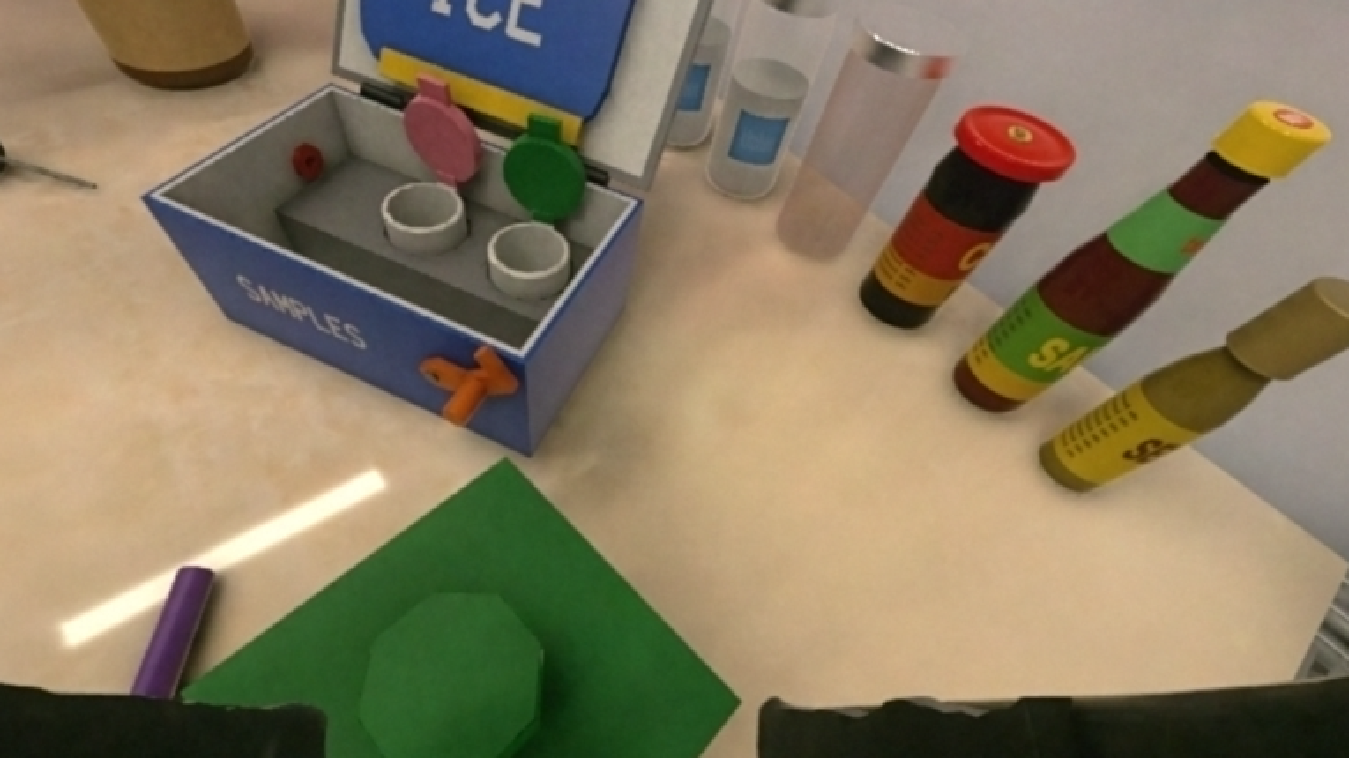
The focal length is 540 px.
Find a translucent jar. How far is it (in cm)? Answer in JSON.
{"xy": [842, 143], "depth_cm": 36.3}
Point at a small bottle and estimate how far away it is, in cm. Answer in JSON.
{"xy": [1127, 429], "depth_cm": 29.8}
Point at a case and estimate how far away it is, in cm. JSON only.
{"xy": [388, 314], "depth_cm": 25.6}
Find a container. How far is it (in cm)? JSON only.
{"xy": [544, 177], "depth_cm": 30.7}
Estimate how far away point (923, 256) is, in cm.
35.5
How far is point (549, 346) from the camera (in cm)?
26.1
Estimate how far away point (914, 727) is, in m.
0.036
